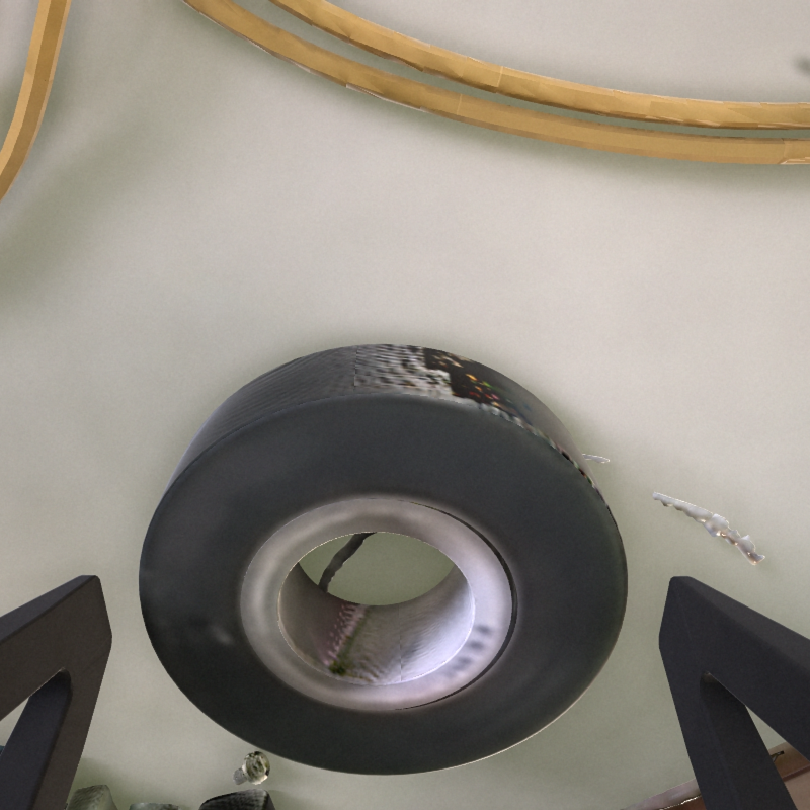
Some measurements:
Which way to the point at <652, 148> from the tool tip, left or right? Answer in a sentence.
Answer: To grasp the point at <652, 148>, the jaws have to slide right.
Could you estimate how far the point at <394, 604> is from the fingertips of the gripper? Round it. Answer in a sentence.
Answer: The point at <394, 604> sits 0.02m from the gripper's fingertips.
Where does the point at <574, 99> sit, left or right, with respect to the gripper? Answer in a sentence.
Answer: The side of the gripper that the point at <574, 99> is on is the right.
